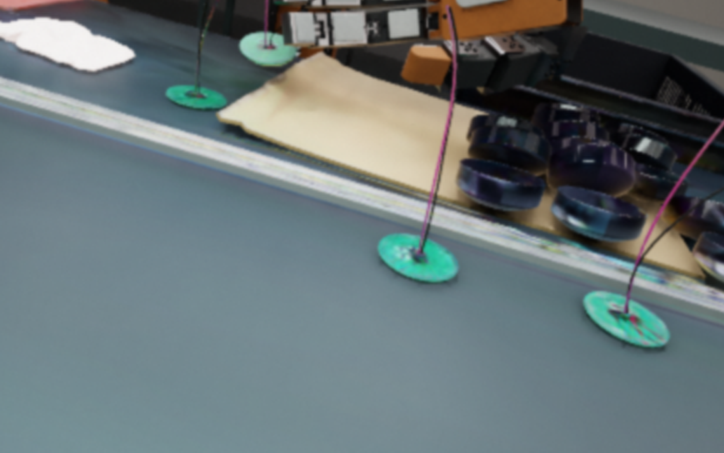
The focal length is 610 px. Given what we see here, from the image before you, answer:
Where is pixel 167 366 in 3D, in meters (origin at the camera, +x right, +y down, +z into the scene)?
(-0.096, 0.069, 0.300)

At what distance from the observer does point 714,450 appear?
347 mm

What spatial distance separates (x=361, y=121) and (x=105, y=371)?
0.429 m

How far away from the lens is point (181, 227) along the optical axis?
0.411m

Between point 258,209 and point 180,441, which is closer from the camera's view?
point 180,441

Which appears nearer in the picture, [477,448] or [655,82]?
[477,448]

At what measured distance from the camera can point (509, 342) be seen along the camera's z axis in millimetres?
388

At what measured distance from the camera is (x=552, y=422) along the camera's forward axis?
1.096 ft

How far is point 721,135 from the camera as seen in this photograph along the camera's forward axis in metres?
0.827

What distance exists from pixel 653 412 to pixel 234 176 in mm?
338

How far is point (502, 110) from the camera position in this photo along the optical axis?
869mm

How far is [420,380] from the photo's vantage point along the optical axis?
33.7 centimetres

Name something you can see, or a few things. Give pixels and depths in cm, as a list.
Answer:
- green disc [613,323]: 42.8 cm
- white cloth [28,37]: 61.9 cm
- tan sheet [390,117]: 69.2 cm
- dark cap [608,222]: 49.7 cm

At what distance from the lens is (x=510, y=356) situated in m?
0.376

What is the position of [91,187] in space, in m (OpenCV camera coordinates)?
(-0.192, -0.028, 0.428)

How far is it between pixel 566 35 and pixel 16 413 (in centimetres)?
48.9

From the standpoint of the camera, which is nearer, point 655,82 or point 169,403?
point 169,403

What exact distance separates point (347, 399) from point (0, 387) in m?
0.159
